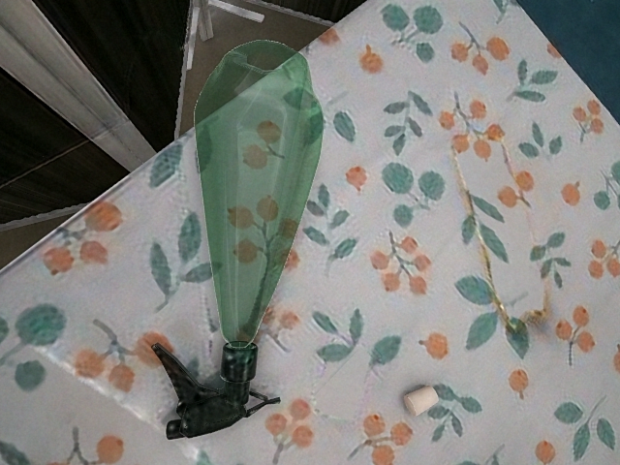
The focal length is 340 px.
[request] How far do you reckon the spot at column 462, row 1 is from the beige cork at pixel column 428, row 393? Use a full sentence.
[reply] The distance from the spot at column 462, row 1 to the beige cork at pixel column 428, row 393 is 16.8 in.
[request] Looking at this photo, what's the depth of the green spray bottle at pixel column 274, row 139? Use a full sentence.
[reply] The green spray bottle at pixel column 274, row 139 has a depth from the camera of 9.9 in.
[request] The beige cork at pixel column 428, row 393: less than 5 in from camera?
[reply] No.
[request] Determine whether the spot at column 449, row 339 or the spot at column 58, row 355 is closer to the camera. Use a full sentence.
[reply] In the depth comparison of the spot at column 449, row 339 and the spot at column 58, row 355, the closer one is the spot at column 58, row 355.
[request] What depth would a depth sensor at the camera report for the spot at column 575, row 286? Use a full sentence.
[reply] The spot at column 575, row 286 is at a depth of 14.8 in.
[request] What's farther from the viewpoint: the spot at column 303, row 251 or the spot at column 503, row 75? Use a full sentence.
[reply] Looking at the spot at column 303, row 251 and the spot at column 503, row 75, the one further back is the spot at column 503, row 75.
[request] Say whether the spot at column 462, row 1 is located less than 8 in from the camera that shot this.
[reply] No.
